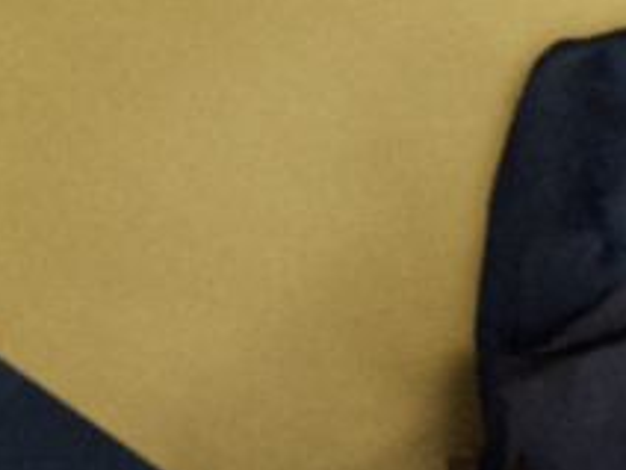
(1) What is the true 3D distance from the point at 574,128 to the point at 618,447? A rough figure will do. Reply in plain English.
Solution: It comes to 4 inches.
(2) What is the true 3D distance from the point at 559,273 to the point at 547,453? A rough figure will do. Reply in plain English.
Solution: It comes to 2 inches.
(3) Camera-to-point at 618,447 range? A rough figure will do. Reply in plain English.
Solution: 6 inches, roughly.
(4) In this image, is the point at 574,128 over 8 inches away from the camera?
Solution: No
(5) camera-to-point at 509,167 minus camera-to-point at 547,453? A rough figure will do. Reply in plain English.
Solution: The point at 509,167 sits 1 inch further back.
